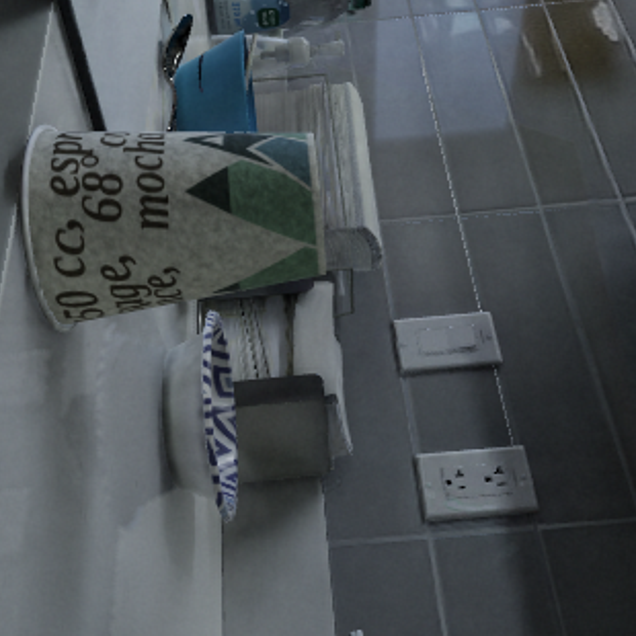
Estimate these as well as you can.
Q: depth check: the spot at (316, 417) vs the spot at (52, 552), which is farther
A: The spot at (316, 417).
Q: For the spot at (286, 319) and the spot at (9, 497), which is farther from the camera?
A: The spot at (286, 319).
Q: Which one is less deep in the scene, the spot at (530, 304) or the spot at (417, 550)?
A: The spot at (417, 550).
Q: Checking: how far is the spot at (557, 288) from my camera right now (centimetres)?
A: Around 101.3 centimeters.
Q: What is the Euclidean distance between the spot at (417, 550) and the spot at (557, 288) (centimetres)?
A: Around 35.7 centimeters.
